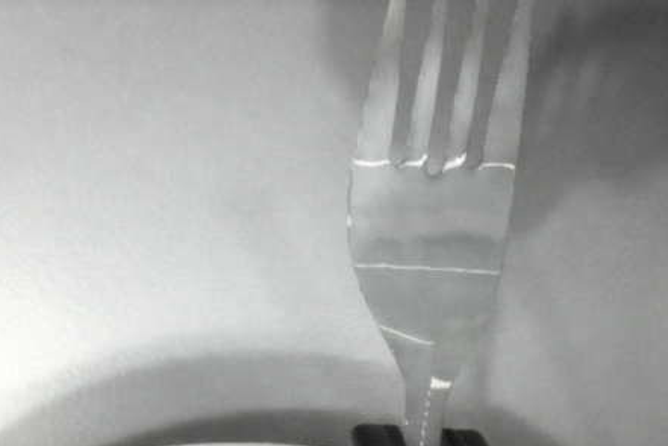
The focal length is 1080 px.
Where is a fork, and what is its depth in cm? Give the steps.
Location: (438, 304)
Endpoints: (348, 241), (504, 259)
Apparent size = √((504 − 348)² + (259 − 241)²) = 157 px
Physical size ≈ 2.3 cm
Depth = focal length × physical size ÷ apparent size = 1080 × 2.3 ÷ 157 = 15.8 cm
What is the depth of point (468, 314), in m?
0.158
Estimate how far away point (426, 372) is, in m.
0.156
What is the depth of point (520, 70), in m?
0.150
